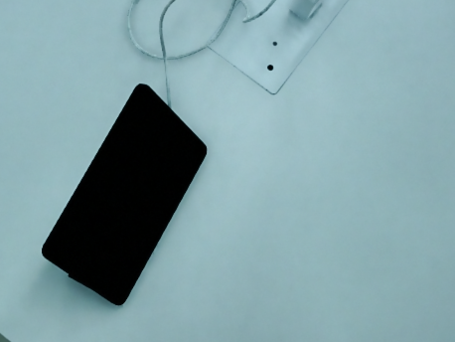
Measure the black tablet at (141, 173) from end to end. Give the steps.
Real span ≈ 23.2 cm
Endpoints: (79, 282), (176, 114)
Span in pixels = sqrt((176 - 79)^2 + (282 - 114)^2) = 194 px
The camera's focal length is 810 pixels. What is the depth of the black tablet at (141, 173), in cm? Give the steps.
Depth = focal length * real span / span in pixels = 810 * 23.2 / 194 = 96.9 cm
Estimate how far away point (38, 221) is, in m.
1.00
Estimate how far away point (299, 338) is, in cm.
98.6
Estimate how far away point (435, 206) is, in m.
1.03
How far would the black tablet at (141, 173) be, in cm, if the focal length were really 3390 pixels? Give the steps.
Depth = focal length * real span / span in pixels = 3390 * 23.2 / 194 = 405.4 cm
